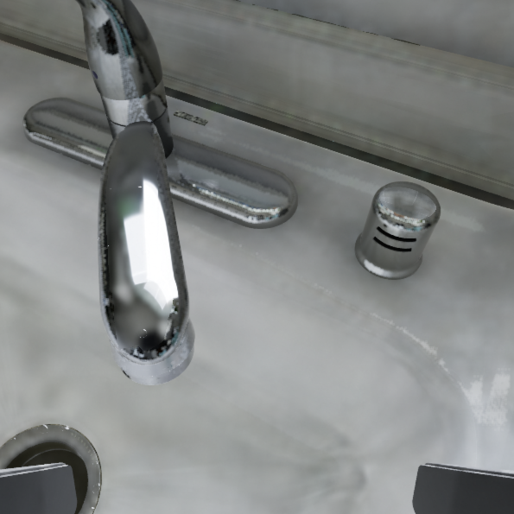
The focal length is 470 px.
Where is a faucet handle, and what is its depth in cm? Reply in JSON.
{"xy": [130, 37], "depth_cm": 29.1}
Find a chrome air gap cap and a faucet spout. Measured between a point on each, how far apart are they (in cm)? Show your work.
Chrome air gap cap: pixel (385, 244), depth ≈ 29.7 cm
Faucet spout: pixel (137, 323), depth ≈ 13.2 cm
Difference in the image plane ≈ 12.6 cm
Depth difference = 29.7 - 13.2 = 16.5 cm
Straight-line distance = √(difference in the image plane² + depth difference²) = √(12.6² + 16.5²) = 20.8 cm
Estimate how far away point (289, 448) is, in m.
0.426
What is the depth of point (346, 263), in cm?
32.7
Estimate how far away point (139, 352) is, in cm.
13.1
